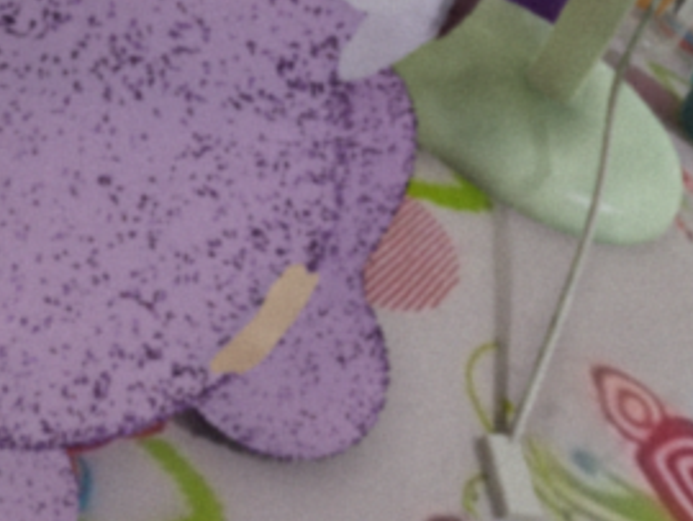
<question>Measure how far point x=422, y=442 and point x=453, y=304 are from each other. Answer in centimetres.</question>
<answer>6.0</answer>
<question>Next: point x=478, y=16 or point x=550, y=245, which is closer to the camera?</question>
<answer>point x=550, y=245</answer>
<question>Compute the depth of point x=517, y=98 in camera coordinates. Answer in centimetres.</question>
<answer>34.3</answer>
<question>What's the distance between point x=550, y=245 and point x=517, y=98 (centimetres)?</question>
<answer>6.8</answer>
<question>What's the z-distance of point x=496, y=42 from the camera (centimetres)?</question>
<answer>37.5</answer>
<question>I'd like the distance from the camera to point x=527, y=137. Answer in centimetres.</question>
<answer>32.6</answer>
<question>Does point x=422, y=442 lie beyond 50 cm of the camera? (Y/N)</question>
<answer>N</answer>
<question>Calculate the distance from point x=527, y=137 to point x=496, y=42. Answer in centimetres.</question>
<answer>7.2</answer>
